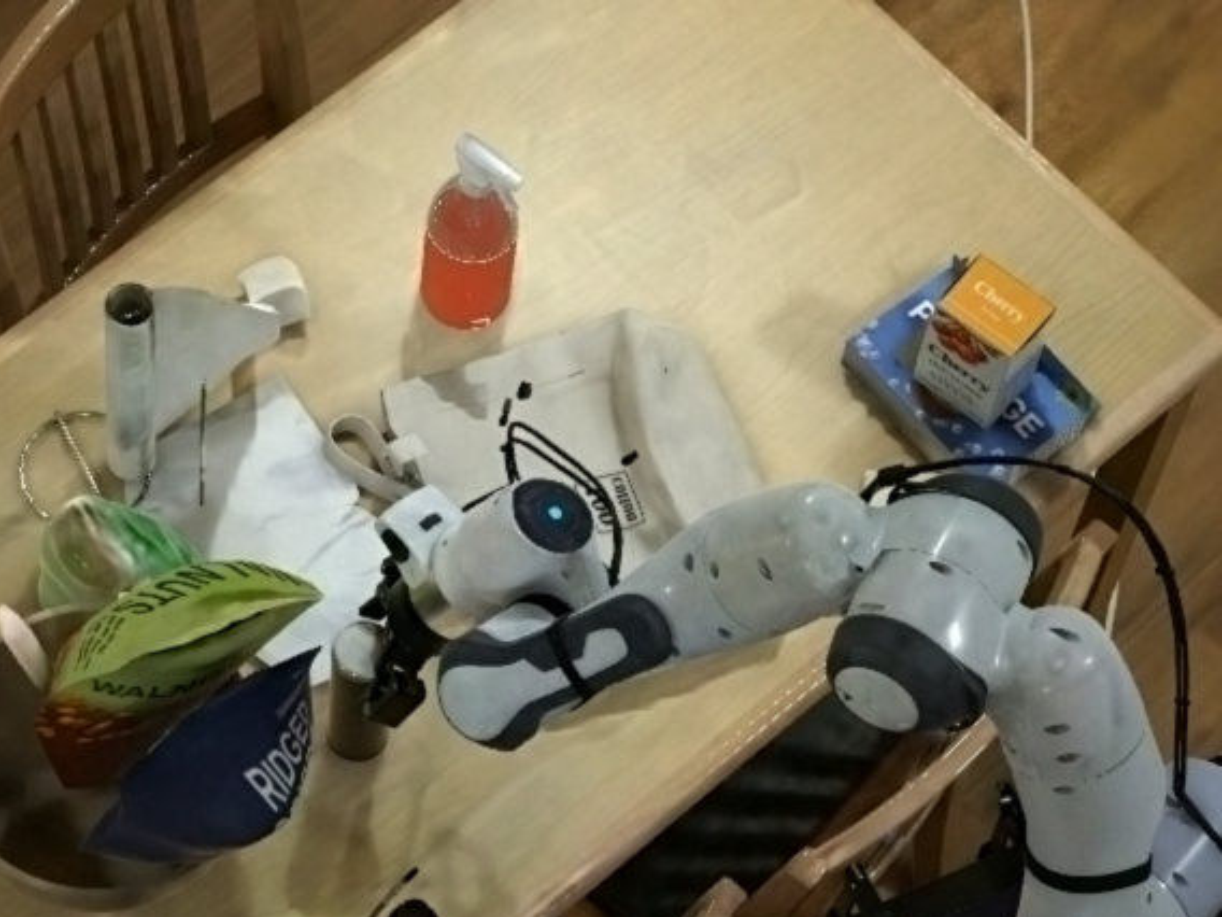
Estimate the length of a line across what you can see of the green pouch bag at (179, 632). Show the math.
Actual size ≈ 24.8 cm
Opposite edges: (45, 751), (257, 564)
Size in the image = sqrt((257 - 45)^2 + (751 - 564)^2) = 283 px
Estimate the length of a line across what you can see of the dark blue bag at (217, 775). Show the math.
Actual size ≈ 12.0 cm
Opposite edges: (180, 719), (260, 839)
Size in the image = sqrt((260 - 180)^2 + (839 - 719)^2) = 144 px
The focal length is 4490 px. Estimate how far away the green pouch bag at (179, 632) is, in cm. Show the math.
Depth = focal length * actual size / size in the image = 4490 * 24.8 / 283 = 393.5 cm
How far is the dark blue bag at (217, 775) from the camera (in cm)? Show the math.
Depth = focal length * actual size / size in the image = 4490 * 12.0 / 144 = 374.2 cm
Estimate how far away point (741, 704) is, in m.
4.02
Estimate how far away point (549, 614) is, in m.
3.58
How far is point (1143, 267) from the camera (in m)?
4.26
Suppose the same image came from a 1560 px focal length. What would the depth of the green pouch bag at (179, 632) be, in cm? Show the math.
Depth = focal length * actual size / size in the image = 1560 * 24.8 / 283 = 136.7 cm
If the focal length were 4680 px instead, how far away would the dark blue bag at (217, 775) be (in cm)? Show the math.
Depth = focal length * actual size / size in the image = 4680 * 12.0 / 144 = 390.0 cm
